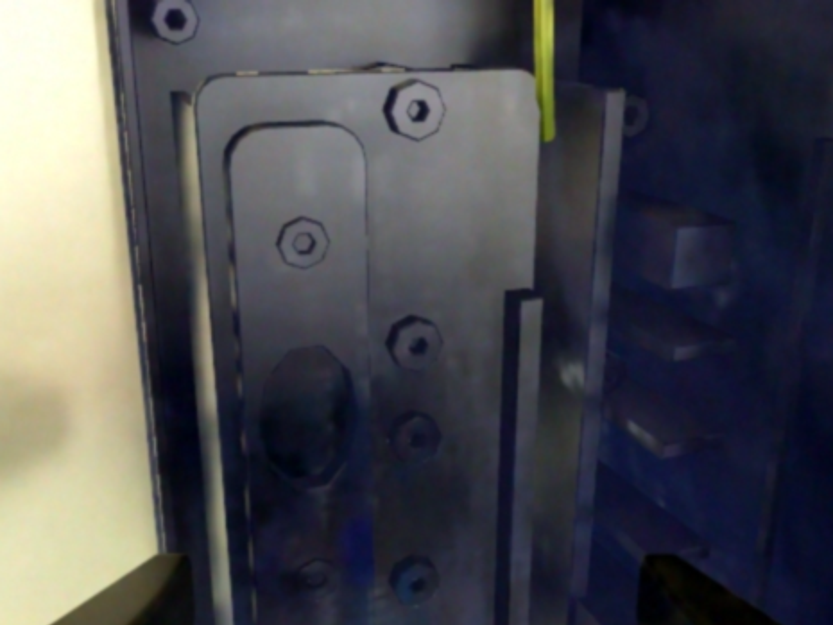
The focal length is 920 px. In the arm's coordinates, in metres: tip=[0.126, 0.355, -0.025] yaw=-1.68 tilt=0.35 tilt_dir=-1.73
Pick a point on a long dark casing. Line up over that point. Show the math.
Long dark casing: at (409, 493)
Going straight down, the gripper lands at: (371, 518)
Offset right in the picture: about 0.007 m
Offset up in the picture: about 0.001 m
Picture right, in the arm's axes = (cos(yaw), sin(yaw)) = (cos(-1.68), sin(-1.68)) = (-0.109, -0.994)
Picture up, in the arm's axes = (-sin(yaw), cos(yaw)) = (0.994, -0.109)
Move = offset right * picture right + offset up * picture up = 0.007 * (-0.109, -0.994) + 0.001 * (0.994, -0.109) = (0.000, -0.007) m
New position = tip + move = (0.126, 0.355) + (0.000, -0.007) = (0.126, 0.348) m
Length of the move = sqrt(0.000^2 + (-0.007)^2) = 0.007 m
Lined up to begin with (within 0.02 m)? 0.007 < 0.02, so yes
